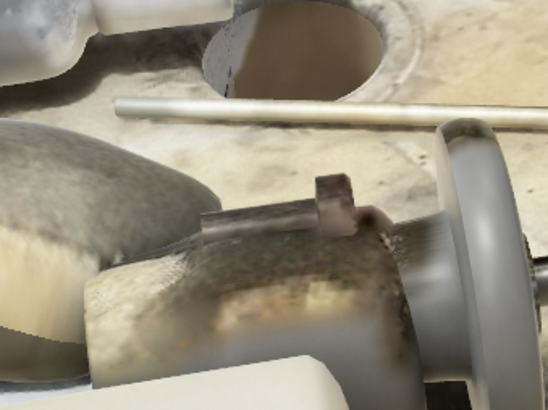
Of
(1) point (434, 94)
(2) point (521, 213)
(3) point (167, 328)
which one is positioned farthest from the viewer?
(1) point (434, 94)

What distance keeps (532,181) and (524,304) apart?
9.7 cm

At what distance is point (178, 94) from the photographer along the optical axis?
45.6 centimetres

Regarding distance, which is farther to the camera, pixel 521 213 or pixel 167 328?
pixel 521 213

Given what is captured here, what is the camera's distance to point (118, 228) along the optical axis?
0.358m

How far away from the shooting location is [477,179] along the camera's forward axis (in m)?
0.331

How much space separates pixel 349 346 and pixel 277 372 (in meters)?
0.035

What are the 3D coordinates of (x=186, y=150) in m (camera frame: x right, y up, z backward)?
(-0.018, 0.011, -0.441)

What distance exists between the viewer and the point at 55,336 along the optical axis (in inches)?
13.85

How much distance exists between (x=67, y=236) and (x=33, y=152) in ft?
0.062

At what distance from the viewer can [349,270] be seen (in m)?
0.341

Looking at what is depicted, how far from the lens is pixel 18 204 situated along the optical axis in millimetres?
354

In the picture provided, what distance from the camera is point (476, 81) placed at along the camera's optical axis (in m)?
0.446

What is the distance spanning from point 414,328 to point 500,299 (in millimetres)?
22

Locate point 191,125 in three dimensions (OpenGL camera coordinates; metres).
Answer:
(-0.018, 0.017, -0.448)

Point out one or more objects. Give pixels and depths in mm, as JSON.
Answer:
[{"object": "thin rod", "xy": [312, 115], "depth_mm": 439}]

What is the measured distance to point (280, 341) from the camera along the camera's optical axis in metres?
0.337

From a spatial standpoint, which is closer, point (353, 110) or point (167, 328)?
point (167, 328)
